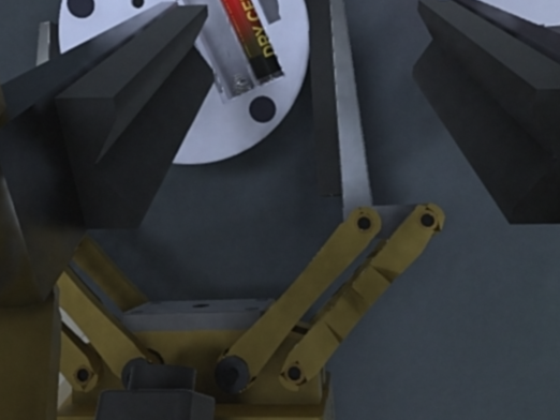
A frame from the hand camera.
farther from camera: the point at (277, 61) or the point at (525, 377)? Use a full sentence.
Between the point at (525, 377) and the point at (277, 61), the one that lies farther from the camera is the point at (525, 377).
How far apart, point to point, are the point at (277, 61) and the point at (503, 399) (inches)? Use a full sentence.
In the real scene, the point at (277, 61) and the point at (503, 399) are separated by 7.0 inches, point to point.
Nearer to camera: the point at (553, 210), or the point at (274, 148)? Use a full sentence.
In the depth comparison of the point at (553, 210) and the point at (274, 148), the closer one is the point at (553, 210).
